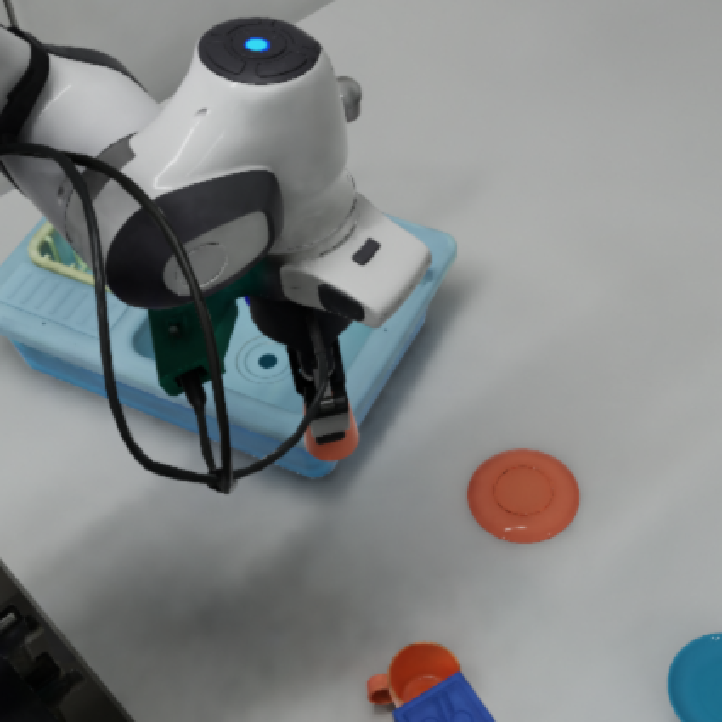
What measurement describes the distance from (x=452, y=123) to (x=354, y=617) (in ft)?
2.01

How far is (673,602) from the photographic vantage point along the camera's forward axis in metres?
1.30

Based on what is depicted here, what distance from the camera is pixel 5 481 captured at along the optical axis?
1.43 m

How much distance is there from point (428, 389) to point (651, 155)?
1.268ft

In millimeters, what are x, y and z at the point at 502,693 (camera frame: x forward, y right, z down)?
(1265, 113, 265)

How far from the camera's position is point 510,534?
1.35 metres

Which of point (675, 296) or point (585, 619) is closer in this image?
point (585, 619)

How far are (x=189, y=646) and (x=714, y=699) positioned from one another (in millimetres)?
425

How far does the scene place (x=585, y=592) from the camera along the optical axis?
131.7 cm

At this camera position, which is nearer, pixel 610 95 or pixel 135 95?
pixel 135 95

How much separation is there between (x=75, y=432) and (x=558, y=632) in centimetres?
48.5

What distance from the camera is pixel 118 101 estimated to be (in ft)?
2.91

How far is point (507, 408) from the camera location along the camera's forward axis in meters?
1.44

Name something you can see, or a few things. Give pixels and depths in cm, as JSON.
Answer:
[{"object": "blue dish", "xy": [709, 675], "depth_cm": 121.5}, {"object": "orange plate", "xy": [510, 507], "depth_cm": 136.4}]

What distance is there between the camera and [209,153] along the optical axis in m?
0.85

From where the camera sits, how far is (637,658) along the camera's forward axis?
1.28 meters

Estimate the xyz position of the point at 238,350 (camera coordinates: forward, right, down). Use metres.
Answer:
(1.462, -0.115, -0.010)

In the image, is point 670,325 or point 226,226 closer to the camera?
point 226,226
